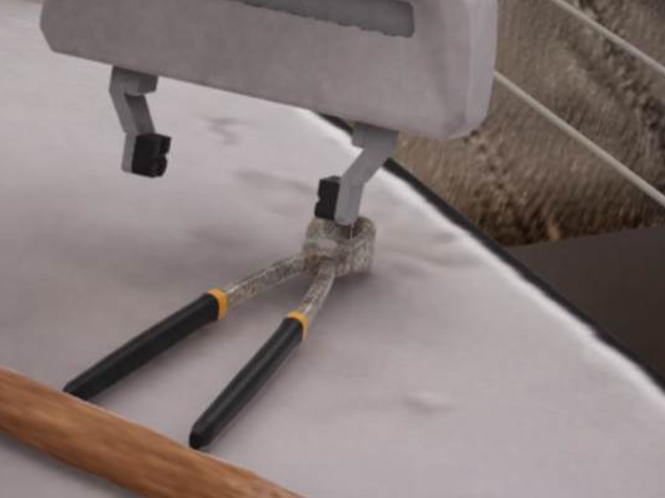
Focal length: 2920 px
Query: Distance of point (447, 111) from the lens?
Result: About 1.22 m.
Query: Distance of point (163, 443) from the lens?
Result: About 1.11 m.
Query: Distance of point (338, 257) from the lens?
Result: About 1.30 m.
